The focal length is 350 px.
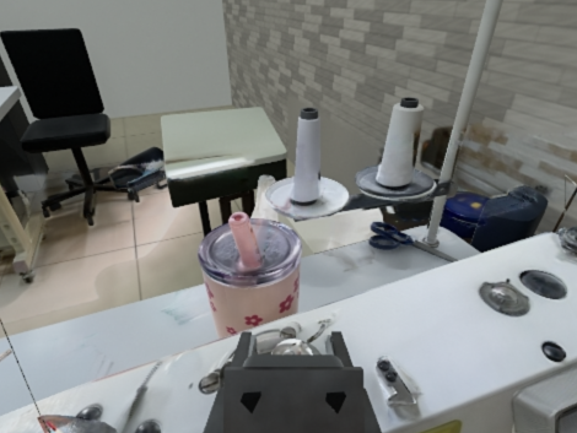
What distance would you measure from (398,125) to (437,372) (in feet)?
1.220

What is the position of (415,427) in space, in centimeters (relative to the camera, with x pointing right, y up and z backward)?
(6.0, -10.0, -15.9)

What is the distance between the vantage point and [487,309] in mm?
206

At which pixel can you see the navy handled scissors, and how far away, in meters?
(392, 233), 0.631 meters

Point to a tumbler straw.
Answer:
[237, 227]

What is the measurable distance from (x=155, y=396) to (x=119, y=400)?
0.016 metres

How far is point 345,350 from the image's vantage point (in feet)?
0.473

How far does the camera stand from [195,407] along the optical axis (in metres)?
0.156

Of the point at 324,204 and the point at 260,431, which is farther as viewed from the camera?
the point at 324,204

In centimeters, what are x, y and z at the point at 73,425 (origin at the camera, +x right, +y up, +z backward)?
(-7.8, -7.6, -12.3)

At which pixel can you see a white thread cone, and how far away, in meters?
(305, 167), 0.470 meters

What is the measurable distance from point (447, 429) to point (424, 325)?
0.052 meters

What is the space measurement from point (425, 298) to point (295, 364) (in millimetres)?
164

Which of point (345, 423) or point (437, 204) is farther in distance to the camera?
point (437, 204)

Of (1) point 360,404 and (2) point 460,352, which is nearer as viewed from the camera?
(1) point 360,404

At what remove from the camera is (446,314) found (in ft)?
0.665

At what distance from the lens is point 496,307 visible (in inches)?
8.15

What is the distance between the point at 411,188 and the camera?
21.21 inches

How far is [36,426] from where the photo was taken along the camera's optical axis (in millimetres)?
150

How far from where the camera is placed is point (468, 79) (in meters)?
0.490
